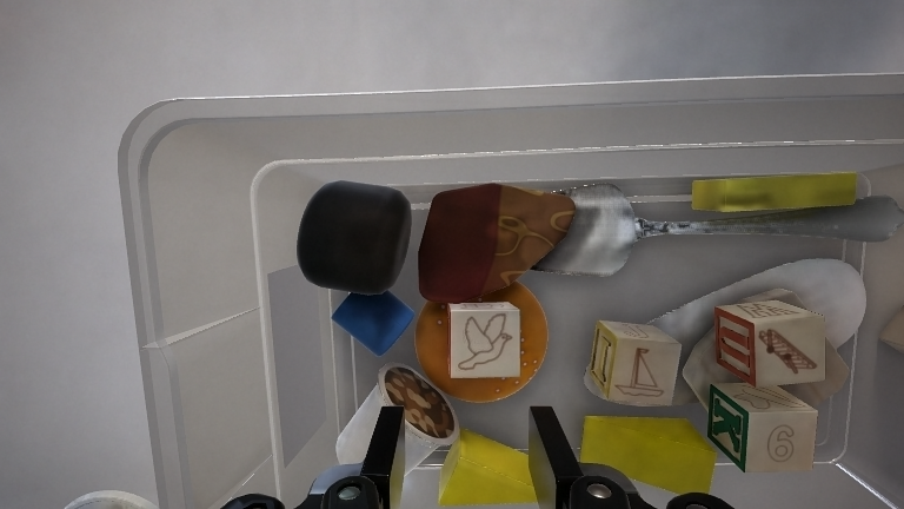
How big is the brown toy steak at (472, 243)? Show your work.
Physical span ≈ 6.0 cm
Endpoints: (422, 235), (543, 255)
Span in the image = √((543 − 422)² + (255 − 235)²) = 123 px
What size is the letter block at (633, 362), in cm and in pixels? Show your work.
Physical span ≈ 4.1 cm
Endpoints: (592, 356), (677, 369)
Span in the image = √((677 − 592)² + (369 − 356)²) = 86 px
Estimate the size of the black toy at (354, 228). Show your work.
Physical span ≈ 4.8 cm
Endpoints: (344, 291), (362, 182)
Span in the image = √((362 − 344)² + (291 − 182)²) = 110 px
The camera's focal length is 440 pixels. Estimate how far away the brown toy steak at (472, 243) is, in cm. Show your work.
Depth = focal length × physical span / span in the image = 440 × 6.0 / 123 = 21.5 cm
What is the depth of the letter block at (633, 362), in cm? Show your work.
Depth = focal length × physical span / span in the image = 440 × 4.1 / 86 = 21.0 cm
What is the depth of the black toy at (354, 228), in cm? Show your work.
Depth = focal length × physical span / span in the image = 440 × 4.8 / 110 = 19.2 cm
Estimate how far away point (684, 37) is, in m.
0.22
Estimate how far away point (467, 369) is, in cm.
18.9
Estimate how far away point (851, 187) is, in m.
0.19
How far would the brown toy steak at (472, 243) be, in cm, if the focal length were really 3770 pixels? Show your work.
Depth = focal length × physical span / span in the image = 3770 × 6.0 / 123 = 183.9 cm
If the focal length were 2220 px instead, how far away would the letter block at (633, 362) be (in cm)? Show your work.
Depth = focal length × physical span / span in the image = 2220 × 4.1 / 86 = 105.8 cm
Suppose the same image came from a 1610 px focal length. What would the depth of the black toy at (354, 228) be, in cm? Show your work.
Depth = focal length × physical span / span in the image = 1610 × 4.8 / 110 = 70.3 cm
